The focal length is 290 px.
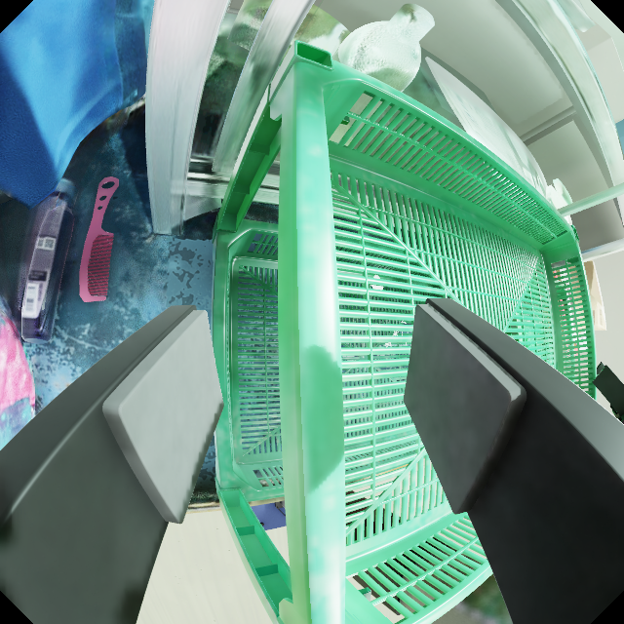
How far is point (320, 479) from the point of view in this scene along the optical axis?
0.217 feet

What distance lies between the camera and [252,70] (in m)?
0.119

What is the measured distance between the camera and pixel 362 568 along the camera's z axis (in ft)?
0.367

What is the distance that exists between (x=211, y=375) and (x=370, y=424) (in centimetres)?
10.7

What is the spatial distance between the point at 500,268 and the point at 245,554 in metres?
0.313

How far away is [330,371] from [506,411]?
49mm

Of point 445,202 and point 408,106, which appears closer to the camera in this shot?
point 408,106

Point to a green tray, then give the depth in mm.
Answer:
[500,253], 241 mm

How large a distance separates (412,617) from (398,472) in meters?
0.086

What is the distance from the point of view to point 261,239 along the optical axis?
30.8 centimetres

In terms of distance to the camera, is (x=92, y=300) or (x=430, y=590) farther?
(x=92, y=300)

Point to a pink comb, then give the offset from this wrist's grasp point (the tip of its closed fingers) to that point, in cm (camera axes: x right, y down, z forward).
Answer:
[87, 253], offset (-25.6, -7.7, 18.8)

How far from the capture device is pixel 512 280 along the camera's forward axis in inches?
9.57

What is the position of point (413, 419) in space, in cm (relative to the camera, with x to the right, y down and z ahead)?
(2.4, 2.5, 6.1)

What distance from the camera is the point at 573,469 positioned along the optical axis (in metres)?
0.018

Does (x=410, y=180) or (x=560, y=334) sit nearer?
(x=410, y=180)

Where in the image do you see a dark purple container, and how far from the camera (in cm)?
[31,323], 19.1 cm

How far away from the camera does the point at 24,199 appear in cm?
15.4

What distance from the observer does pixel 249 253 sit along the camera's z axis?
334mm

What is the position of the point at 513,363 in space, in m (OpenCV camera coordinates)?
(0.028, 0.007, 0.033)
